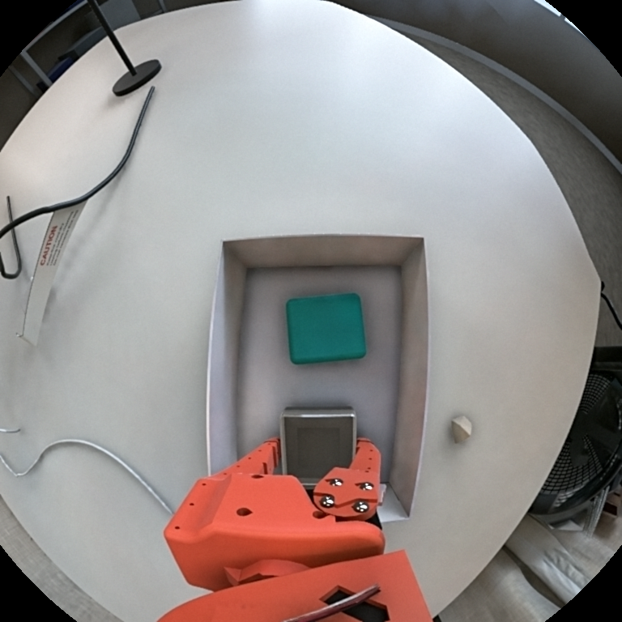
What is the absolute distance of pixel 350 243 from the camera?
0.146 meters

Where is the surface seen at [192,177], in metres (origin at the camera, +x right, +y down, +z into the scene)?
(-0.107, -0.121, 0.206)

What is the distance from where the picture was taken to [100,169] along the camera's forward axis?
218 mm

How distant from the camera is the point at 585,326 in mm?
171

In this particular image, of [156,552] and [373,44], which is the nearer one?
[156,552]

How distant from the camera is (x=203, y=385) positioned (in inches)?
6.95

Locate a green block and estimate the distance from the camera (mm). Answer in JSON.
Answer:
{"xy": [342, 329], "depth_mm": 162}

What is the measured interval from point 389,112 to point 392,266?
176 mm

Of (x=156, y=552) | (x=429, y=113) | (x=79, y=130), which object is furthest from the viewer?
(x=79, y=130)

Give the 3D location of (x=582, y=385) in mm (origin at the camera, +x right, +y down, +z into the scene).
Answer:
(273, 75, 162)

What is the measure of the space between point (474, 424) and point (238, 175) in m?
0.278

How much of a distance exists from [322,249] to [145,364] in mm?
160

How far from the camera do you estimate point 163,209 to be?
20.2 cm

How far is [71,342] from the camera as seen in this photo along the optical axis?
0.185m

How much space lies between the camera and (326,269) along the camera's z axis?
0.184 m

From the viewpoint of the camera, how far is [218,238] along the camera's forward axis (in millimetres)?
194

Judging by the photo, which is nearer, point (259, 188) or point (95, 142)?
point (259, 188)

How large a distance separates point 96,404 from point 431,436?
278 mm
